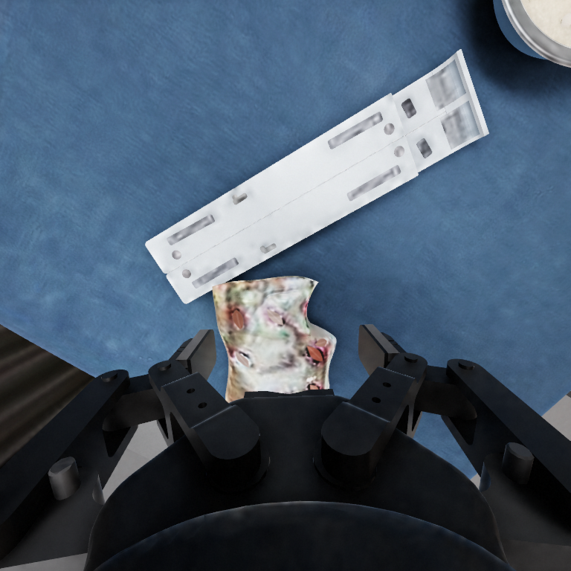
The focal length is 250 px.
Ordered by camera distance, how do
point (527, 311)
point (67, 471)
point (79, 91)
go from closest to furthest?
point (67, 471) → point (79, 91) → point (527, 311)

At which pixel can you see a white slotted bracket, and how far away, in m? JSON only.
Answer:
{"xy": [268, 210], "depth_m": 0.192}

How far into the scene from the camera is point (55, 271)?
0.732 feet

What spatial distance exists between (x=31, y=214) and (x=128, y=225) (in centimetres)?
8.2

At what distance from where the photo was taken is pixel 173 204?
209 mm

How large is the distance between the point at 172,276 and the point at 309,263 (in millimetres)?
116

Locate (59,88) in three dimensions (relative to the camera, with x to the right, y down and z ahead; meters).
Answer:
(-0.172, -0.150, 0.189)

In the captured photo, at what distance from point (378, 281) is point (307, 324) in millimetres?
76

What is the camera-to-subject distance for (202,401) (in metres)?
0.07

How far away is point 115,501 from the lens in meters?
0.05

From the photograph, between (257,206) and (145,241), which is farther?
(145,241)

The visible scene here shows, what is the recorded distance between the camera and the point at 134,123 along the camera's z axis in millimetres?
194

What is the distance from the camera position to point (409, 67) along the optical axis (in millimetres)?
184

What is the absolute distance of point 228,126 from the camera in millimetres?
194

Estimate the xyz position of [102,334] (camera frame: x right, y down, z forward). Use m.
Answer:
(-0.174, 0.047, 0.238)

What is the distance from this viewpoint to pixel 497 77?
0.18 m

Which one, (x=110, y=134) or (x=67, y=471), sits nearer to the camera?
(x=67, y=471)

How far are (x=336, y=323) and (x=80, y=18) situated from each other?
0.996ft
